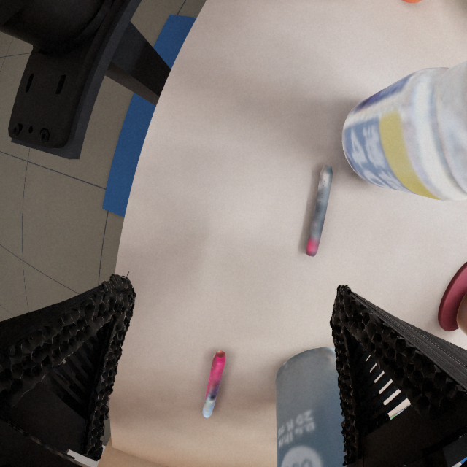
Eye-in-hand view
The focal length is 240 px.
Operator: Gripper needs to face the pen at pixel (215,372). What's the shift across and up/down in inches? Roughly is fine.
Robot: 1 inch left and 5 inches down, then it's aligned.
Operator: How far to the side of the end effector does the surface at (68,42) lie in inches? Roughly is fine.
Robot: It comes to 4 inches left.
Operator: The plastic bottle at pixel (381,152): offset from the fingertips, in the hand frame in inches? Roughly is fine.
Robot: Shift 3 inches right, 2 inches up and 1 inch forward.
